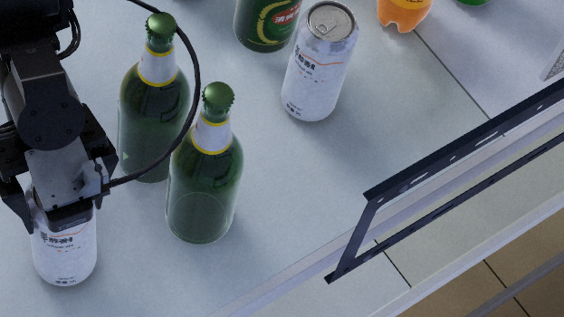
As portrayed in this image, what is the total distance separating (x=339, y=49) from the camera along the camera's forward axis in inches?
48.53

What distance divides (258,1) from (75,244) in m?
0.363

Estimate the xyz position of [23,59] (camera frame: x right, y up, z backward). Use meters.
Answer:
(-0.212, 0.081, -0.943)

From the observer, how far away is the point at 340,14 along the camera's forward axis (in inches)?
49.13

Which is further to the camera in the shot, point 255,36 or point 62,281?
point 255,36

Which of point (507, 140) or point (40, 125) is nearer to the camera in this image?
point (40, 125)

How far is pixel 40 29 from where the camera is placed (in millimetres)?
981

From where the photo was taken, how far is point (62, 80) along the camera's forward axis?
92.7 cm

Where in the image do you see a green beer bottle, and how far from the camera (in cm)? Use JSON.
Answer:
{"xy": [207, 195], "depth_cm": 115.7}

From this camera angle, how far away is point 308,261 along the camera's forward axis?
4.197ft

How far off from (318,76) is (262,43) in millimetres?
132

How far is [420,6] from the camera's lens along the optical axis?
1390 mm

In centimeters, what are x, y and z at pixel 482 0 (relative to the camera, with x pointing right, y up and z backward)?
(25.5, 20.1, -146.5)

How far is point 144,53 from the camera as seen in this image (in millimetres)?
1123

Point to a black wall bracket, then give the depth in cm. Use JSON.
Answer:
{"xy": [544, 97], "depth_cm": 119.4}

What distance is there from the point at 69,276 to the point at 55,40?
0.320 meters

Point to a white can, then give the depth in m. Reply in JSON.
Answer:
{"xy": [331, 43], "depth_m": 1.228}

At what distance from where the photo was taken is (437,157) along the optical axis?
113.6 centimetres

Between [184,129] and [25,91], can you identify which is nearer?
[25,91]
